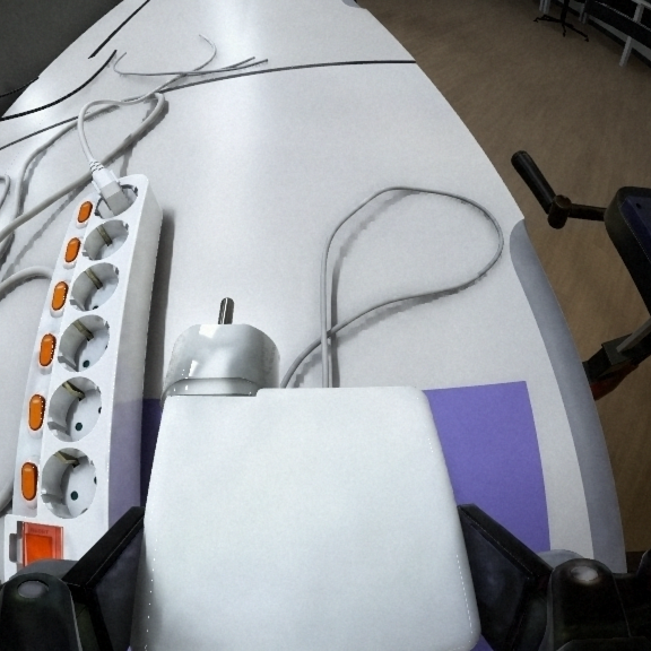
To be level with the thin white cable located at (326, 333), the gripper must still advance 0.127 m.
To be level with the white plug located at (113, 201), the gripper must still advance 0.163 m.
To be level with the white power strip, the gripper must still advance 0.133 m.
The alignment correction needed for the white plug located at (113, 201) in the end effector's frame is 0.133 m to the left and 0.156 m up.
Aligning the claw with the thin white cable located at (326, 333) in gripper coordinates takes 0.019 m to the right and 0.056 m up.
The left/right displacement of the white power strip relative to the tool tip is 0.132 m to the left.
